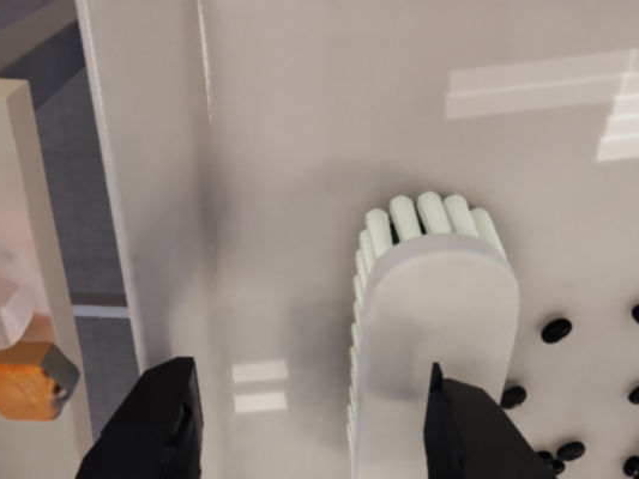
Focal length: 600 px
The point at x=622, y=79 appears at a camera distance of 5.3 inches.
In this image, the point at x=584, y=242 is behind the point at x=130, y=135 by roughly 1.8 inches.
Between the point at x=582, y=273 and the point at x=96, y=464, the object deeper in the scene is the point at x=582, y=273.
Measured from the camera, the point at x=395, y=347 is 5.4 inches away.
